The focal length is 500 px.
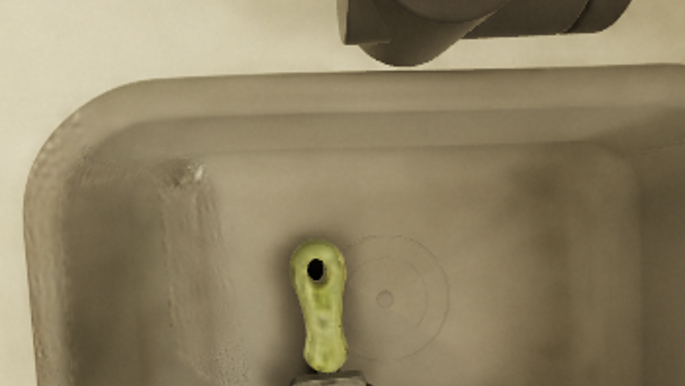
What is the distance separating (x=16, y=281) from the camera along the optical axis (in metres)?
0.149

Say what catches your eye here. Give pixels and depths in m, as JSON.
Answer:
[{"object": "spatula", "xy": [333, 357], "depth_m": 0.208}]

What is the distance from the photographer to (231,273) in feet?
0.729

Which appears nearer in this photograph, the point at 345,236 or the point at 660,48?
the point at 660,48

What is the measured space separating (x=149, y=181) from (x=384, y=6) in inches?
5.37

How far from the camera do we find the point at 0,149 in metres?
0.147

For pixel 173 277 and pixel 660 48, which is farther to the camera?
pixel 173 277

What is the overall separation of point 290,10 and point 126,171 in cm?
8.6

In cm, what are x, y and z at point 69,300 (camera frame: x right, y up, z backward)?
(-8.6, -3.4, -14.8)

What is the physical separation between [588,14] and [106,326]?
0.177 metres

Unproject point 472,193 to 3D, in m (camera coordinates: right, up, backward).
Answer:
(0.058, 0.000, -0.232)

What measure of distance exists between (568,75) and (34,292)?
177 millimetres

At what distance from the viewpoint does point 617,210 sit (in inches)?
9.07

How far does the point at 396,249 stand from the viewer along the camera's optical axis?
0.229 m

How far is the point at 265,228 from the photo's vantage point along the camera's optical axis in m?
0.223

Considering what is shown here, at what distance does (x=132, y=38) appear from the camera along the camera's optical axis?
5.89 inches

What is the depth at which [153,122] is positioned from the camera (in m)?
0.149
